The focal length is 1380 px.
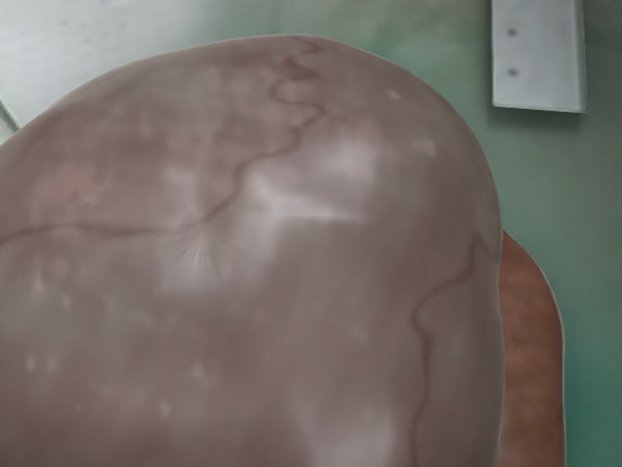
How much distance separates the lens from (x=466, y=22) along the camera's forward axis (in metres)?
0.212

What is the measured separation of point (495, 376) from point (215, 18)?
0.091 m

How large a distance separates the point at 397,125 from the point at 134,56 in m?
0.074

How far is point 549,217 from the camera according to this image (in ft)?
0.638

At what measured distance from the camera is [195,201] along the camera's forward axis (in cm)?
13.2

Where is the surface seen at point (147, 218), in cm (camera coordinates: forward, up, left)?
(13.1, 0.1, 1.6)

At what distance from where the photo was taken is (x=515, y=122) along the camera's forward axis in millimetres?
203

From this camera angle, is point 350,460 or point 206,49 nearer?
point 350,460

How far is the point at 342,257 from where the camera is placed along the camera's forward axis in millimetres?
131

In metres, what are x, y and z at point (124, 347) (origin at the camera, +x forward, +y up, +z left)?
(0.127, -0.011, 0.017)

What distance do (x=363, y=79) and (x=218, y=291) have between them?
0.101ft

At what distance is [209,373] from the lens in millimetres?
127

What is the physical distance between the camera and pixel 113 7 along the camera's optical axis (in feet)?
0.680

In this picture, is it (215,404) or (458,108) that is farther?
(458,108)

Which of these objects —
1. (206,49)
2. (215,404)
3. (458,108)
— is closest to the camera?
(215,404)

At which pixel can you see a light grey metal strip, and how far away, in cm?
(524, 34), 20.7 cm

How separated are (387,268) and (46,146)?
1.43 inches

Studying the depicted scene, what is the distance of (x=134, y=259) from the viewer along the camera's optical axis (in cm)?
12.9
